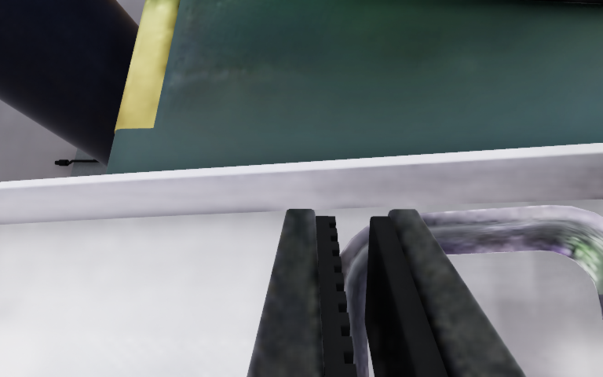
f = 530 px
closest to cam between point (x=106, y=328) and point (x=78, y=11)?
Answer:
point (x=106, y=328)
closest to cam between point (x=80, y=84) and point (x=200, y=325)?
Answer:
point (x=200, y=325)
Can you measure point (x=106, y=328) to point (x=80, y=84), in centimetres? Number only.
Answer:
52.0
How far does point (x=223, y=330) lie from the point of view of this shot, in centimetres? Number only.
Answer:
11.8
